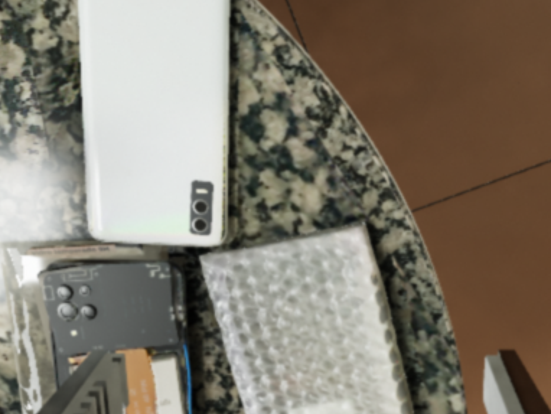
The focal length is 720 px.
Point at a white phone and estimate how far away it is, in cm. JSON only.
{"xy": [173, 163], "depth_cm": 37.4}
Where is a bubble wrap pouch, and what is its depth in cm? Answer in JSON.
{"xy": [271, 313], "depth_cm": 39.2}
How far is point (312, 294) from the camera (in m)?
0.39
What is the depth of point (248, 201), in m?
0.39
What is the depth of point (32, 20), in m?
0.36
